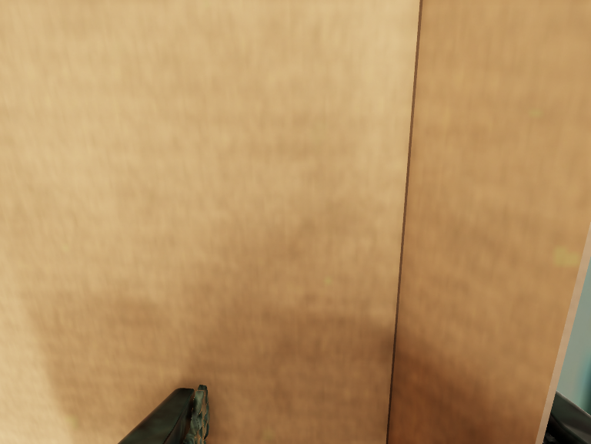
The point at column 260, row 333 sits 10.0 cm from the camera.
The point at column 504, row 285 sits 7.0 cm from the camera.
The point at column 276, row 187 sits 8.6 cm from the camera.
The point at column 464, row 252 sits 7.5 cm from the camera.
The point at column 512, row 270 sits 6.9 cm from the camera.
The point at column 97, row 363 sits 11.3 cm from the camera.
